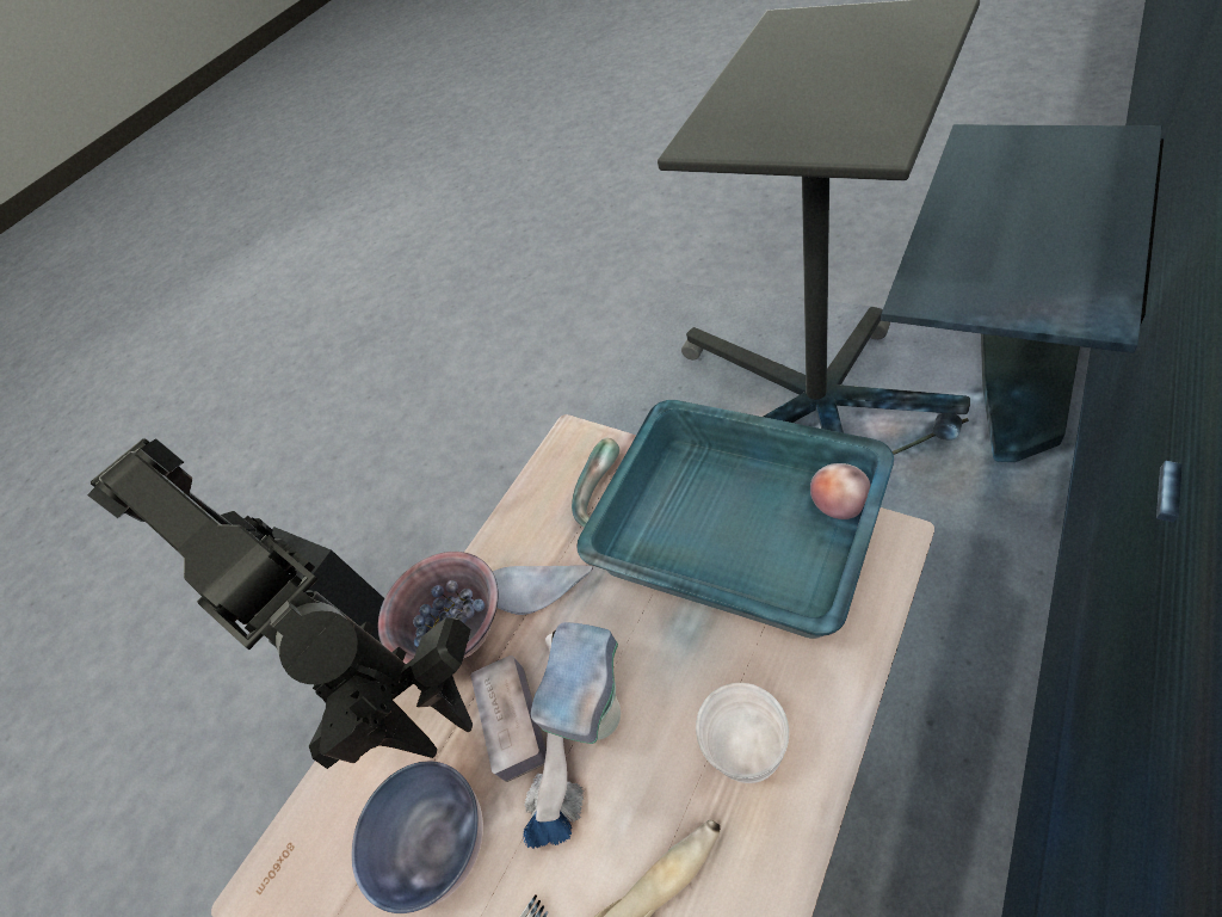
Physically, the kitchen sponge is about 12 cm in length.
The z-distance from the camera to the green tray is 96 cm.
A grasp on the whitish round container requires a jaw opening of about 10 cm.
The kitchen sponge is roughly 8 cm across.
